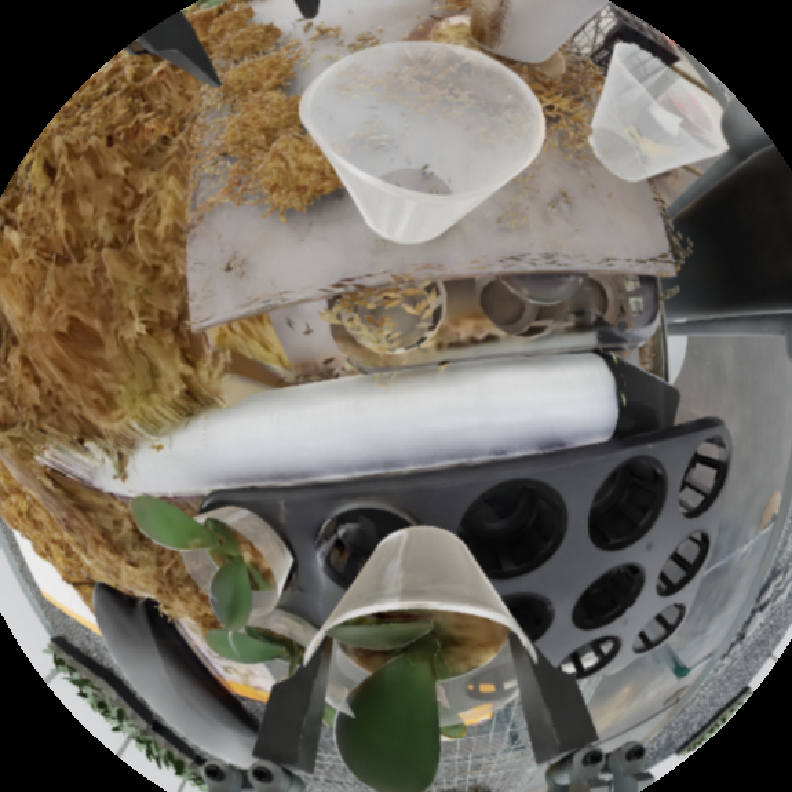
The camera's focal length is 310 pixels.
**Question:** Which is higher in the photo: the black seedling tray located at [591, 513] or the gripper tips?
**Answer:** The black seedling tray located at [591, 513] is higher in the photo.

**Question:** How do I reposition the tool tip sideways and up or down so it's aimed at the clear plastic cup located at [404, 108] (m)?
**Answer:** That's 0.007 metres left and 0.207 metres up.

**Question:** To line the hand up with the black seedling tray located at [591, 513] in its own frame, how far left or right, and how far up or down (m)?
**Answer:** It's 0.152 metres right and 0.040 metres down.

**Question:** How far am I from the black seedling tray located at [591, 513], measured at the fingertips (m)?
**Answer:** approx 0.195 metres

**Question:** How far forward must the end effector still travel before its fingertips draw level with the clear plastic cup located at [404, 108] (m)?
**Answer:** Close to 0.050 metres.

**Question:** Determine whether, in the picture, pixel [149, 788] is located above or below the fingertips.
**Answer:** Pixel [149, 788] appears below the fingertips in the picture.

